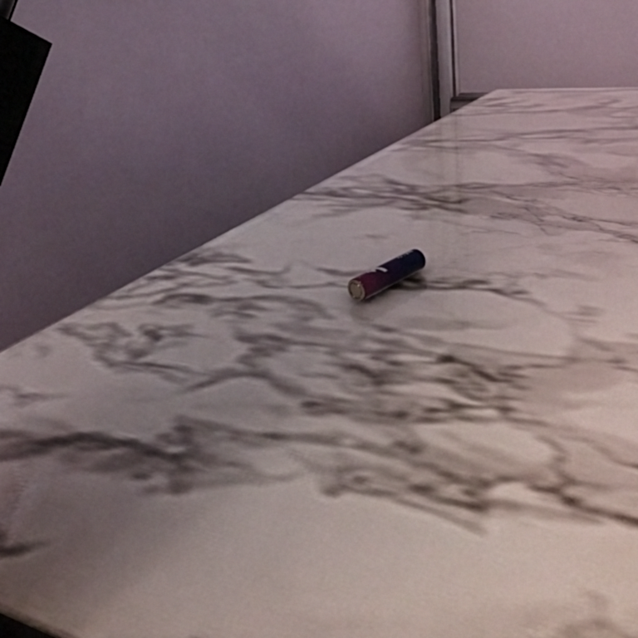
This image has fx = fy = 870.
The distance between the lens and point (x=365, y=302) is 14.6 in.
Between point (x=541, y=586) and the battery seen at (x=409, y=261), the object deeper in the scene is the battery seen at (x=409, y=261).
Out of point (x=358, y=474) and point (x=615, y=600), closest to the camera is point (x=615, y=600).
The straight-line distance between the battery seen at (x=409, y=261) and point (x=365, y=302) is 1.2 in.
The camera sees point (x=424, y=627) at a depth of 7.6 in.
